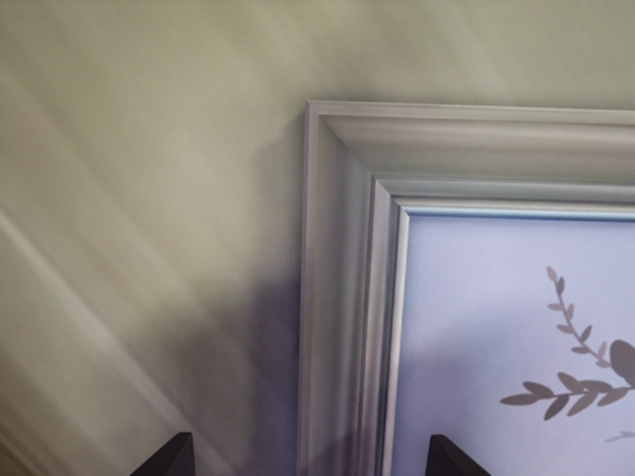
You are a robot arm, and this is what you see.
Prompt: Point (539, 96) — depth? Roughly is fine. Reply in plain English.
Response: The estimated depth of point (539, 96) from the camera is 5 in.

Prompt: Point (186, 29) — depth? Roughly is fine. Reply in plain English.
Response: Seen from the camera, point (186, 29) lies at a depth of 4 in.

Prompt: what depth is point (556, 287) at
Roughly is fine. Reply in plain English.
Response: The estimated depth of point (556, 287) from the camera is 5 in.

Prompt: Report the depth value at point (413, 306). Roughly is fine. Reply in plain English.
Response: Measured from the camera, point (413, 306) is 5 in away.

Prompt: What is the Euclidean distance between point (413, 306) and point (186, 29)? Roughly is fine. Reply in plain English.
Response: The real-world distance between point (413, 306) and point (186, 29) is approximately 4 in.

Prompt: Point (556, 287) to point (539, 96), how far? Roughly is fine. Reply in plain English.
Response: Measured in 3D, the distance from point (556, 287) to point (539, 96) is 2 in.

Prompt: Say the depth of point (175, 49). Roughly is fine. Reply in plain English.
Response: The camera sees point (175, 49) at a depth of 5 in.

